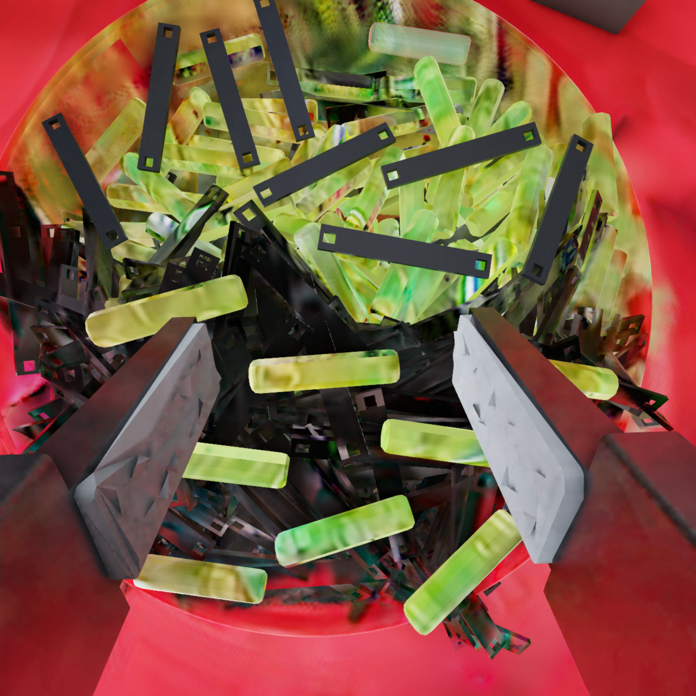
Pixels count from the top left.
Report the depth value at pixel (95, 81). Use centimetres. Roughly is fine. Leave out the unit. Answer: 15
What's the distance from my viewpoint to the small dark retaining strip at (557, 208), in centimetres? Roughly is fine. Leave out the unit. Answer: 12
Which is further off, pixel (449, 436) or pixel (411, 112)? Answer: pixel (411, 112)
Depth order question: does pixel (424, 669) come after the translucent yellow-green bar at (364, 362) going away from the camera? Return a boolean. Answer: true
